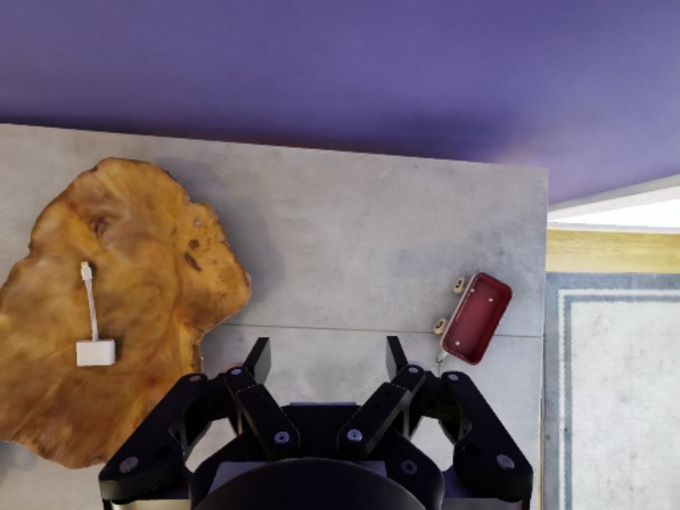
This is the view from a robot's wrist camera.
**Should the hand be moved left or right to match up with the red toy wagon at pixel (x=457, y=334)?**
right

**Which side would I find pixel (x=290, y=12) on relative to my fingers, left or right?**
left

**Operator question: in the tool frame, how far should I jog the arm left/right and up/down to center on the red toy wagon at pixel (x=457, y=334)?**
146 millimeters to the right and 61 millimeters down

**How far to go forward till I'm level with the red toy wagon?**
141 millimeters

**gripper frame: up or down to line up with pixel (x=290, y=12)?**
up

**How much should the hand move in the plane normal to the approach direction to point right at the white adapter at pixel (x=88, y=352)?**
269 millimeters to the left and 69 millimeters down

